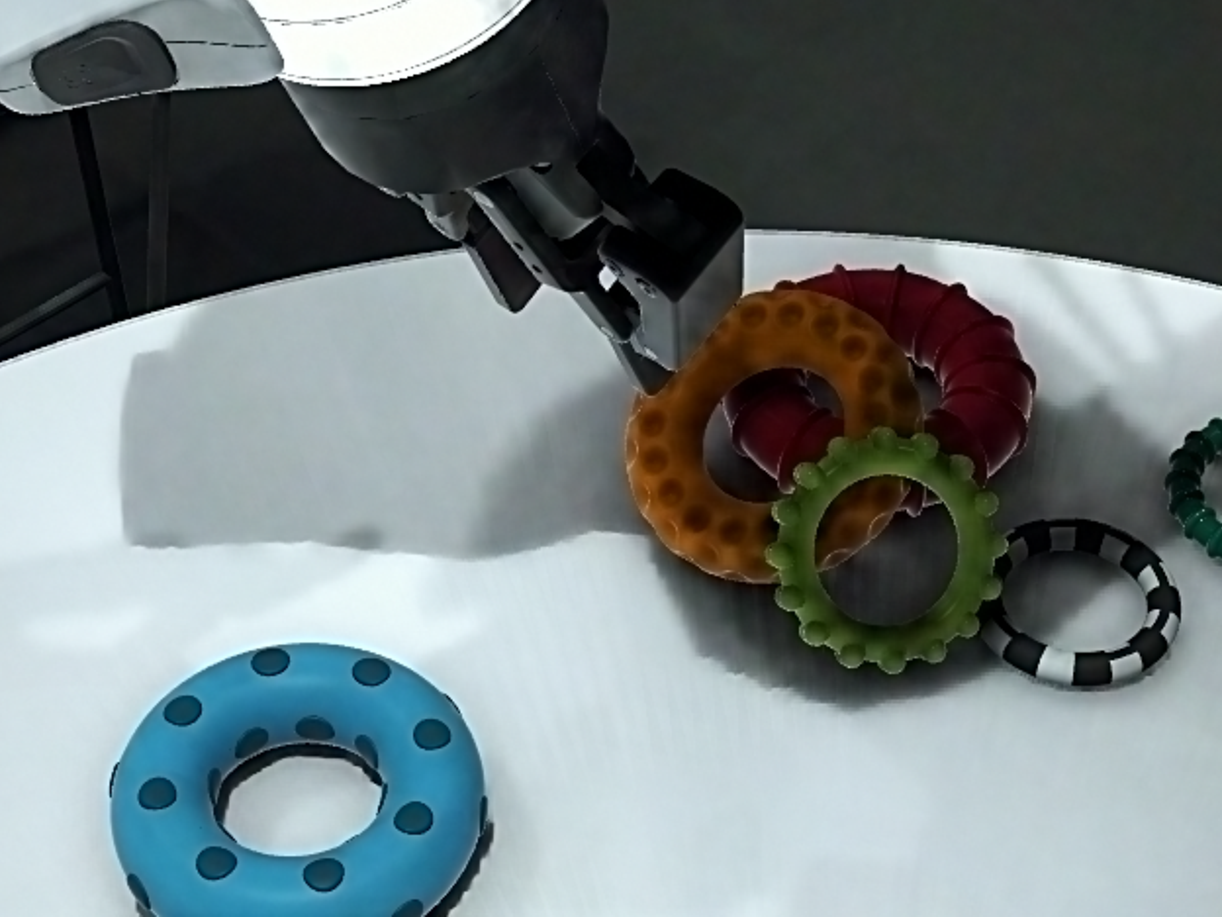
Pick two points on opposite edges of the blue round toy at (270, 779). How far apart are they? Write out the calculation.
Real span ≈ 9.6 cm
Edge pixels: (110, 779), (485, 779)
Span in the image = 485 - 110 = 375 px
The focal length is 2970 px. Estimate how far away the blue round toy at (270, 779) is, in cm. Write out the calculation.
Distance from the camera = focal length * real span / span in the image = 2970 * 9.6 / 375 = 76.0 cm
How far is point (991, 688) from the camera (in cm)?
83.0
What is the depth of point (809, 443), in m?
0.863
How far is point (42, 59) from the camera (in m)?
0.626
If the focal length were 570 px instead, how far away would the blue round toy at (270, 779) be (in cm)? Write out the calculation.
Distance from the camera = focal length * real span / span in the image = 570 * 9.6 / 375 = 14.6 cm
